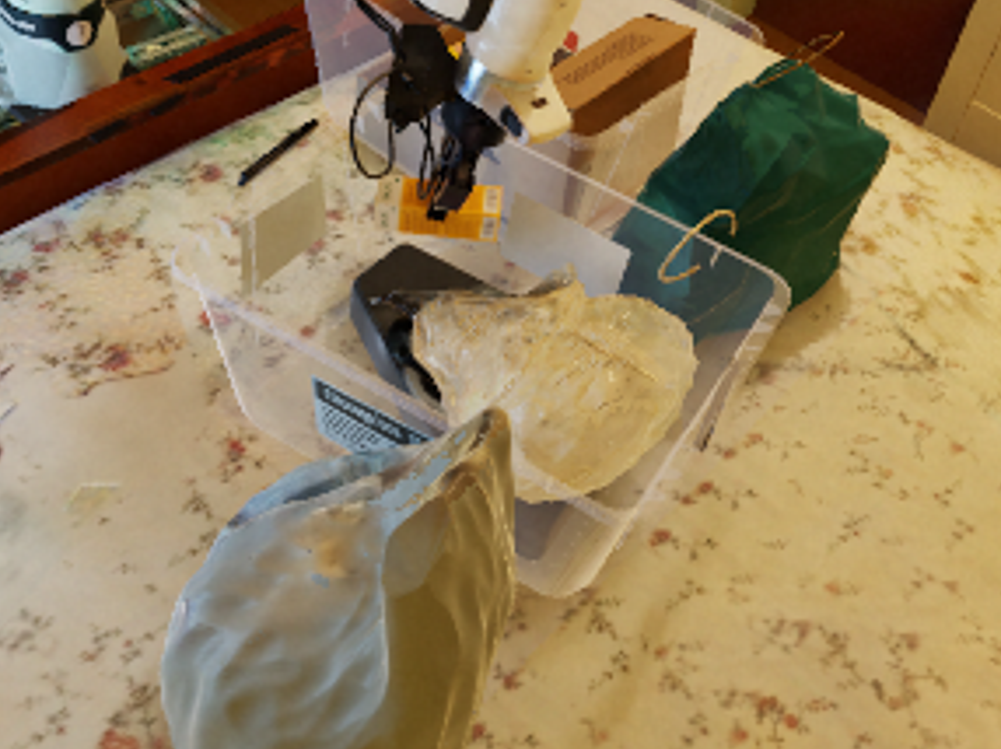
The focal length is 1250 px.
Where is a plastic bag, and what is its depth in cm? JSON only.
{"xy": [351, 617], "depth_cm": 97.5}
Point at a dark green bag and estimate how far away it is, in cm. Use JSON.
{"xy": [813, 159], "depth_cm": 145.4}
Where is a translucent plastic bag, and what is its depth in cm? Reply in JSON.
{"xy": [631, 400], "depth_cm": 120.9}
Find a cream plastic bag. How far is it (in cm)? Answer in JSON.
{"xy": [446, 330], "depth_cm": 133.6}
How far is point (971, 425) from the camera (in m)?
1.554
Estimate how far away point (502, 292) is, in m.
1.498
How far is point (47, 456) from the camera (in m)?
1.277
